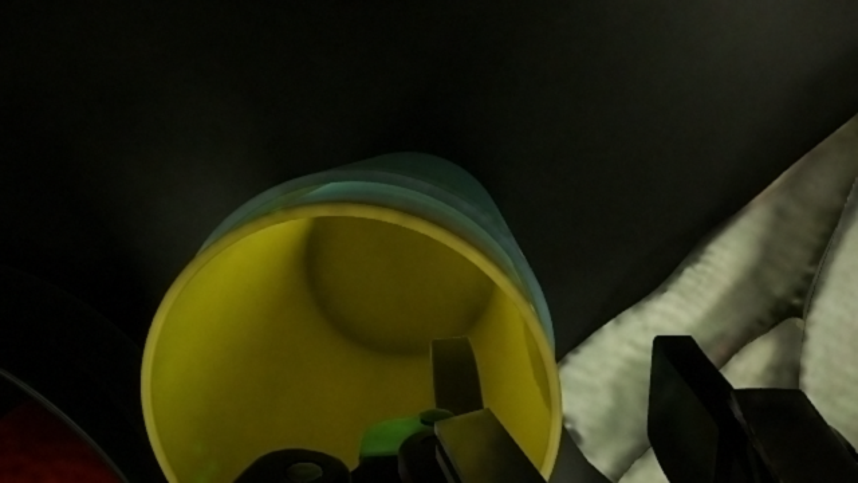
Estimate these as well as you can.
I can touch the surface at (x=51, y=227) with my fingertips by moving 0.13m to the left, 0.00m up and 0.11m forward.
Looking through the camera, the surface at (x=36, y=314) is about 0.22m away.
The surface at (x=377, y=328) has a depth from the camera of 0.25m.
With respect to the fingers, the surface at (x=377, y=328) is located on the left.
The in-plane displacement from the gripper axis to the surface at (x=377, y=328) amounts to 0.04m to the left and 0.02m down.
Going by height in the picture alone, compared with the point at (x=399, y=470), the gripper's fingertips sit higher.
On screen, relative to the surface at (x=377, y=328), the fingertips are lower.
